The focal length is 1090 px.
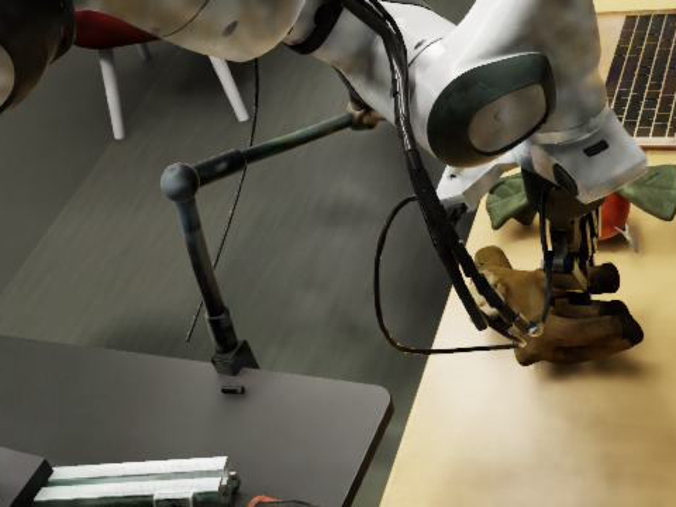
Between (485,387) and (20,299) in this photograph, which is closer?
(485,387)

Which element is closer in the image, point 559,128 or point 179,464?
point 559,128

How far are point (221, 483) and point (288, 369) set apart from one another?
1.241 m

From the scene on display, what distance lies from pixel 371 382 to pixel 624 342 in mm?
1182

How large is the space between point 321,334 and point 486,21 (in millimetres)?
1521

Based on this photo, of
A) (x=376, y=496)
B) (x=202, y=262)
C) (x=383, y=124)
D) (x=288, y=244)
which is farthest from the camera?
(x=383, y=124)

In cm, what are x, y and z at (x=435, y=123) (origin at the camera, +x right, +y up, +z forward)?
(7.4, 9.8, 81.9)

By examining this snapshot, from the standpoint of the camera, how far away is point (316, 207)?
2628 millimetres

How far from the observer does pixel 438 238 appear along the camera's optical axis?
2.573 feet

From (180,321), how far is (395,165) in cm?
65.5

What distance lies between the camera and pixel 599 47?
86.3 centimetres

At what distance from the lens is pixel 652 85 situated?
1.348 m

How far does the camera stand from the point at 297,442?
1.067 meters

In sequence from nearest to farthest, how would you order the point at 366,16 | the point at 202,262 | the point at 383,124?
the point at 366,16, the point at 202,262, the point at 383,124

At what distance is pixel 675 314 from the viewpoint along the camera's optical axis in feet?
3.529

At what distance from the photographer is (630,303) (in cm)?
110.3

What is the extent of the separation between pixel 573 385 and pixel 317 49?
41.8 centimetres

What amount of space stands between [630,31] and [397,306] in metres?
0.976

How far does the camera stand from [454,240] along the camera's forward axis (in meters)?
0.781

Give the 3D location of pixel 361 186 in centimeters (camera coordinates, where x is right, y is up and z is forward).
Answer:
(5.7, 16.3, 264.3)

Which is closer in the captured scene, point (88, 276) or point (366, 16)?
point (366, 16)

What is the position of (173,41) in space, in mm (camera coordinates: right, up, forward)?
(-105, 136, 703)

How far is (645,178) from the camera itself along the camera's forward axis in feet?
3.712
